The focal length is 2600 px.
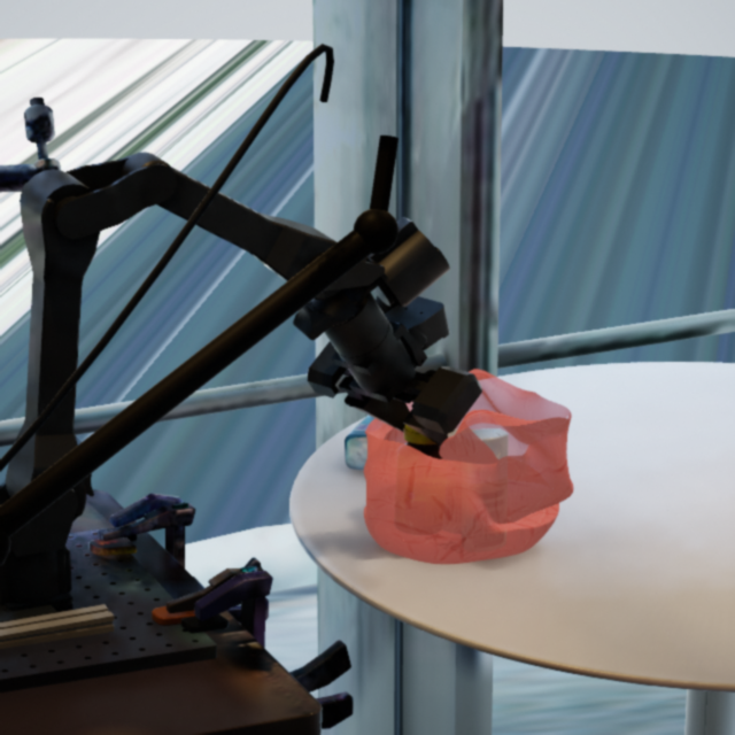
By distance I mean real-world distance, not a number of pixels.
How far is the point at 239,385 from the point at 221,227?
1086mm

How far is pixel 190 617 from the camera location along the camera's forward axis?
7.790 ft

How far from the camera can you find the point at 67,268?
7.520 feet

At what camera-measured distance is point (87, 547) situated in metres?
2.55

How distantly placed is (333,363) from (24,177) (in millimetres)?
470

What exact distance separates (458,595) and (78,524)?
0.42 meters

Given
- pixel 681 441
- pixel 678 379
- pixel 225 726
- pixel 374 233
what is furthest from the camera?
pixel 678 379

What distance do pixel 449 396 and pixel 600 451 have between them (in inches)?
17.61

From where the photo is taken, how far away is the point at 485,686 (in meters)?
3.68

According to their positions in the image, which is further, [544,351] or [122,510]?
[544,351]

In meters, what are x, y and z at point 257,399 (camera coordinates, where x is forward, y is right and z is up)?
(3.423, -0.144, -0.042)

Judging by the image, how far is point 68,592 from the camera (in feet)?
7.87

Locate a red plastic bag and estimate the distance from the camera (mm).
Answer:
(465, 493), 2504 mm

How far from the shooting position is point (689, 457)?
2.83 metres

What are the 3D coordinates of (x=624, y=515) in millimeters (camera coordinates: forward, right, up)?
(2674, 264, -152)

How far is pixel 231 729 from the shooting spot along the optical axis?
220.6 cm

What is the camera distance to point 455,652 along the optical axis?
3641 mm

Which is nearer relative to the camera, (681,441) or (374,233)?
(374,233)
